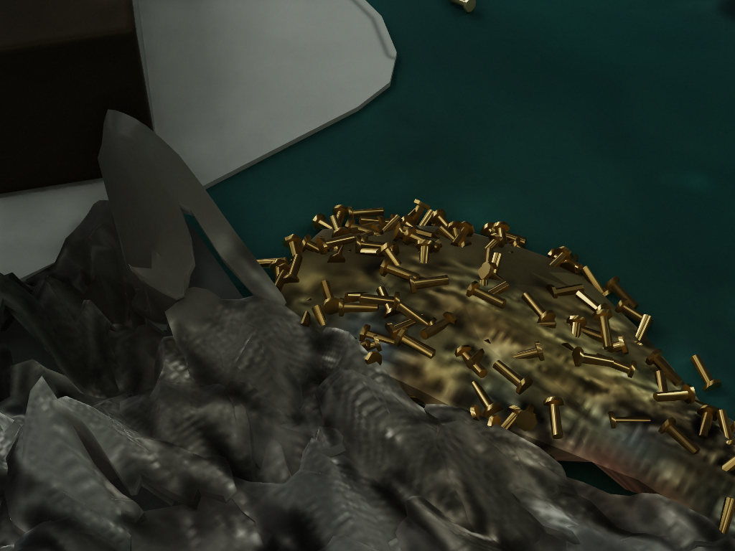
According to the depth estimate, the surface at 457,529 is 0.268 meters from the camera.
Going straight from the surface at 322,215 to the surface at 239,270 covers 0.039 meters.
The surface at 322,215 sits 0.342 meters from the camera.
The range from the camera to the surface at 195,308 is 0.307 meters.
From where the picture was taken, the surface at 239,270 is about 0.310 meters away.
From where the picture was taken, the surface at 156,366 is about 0.303 meters away.
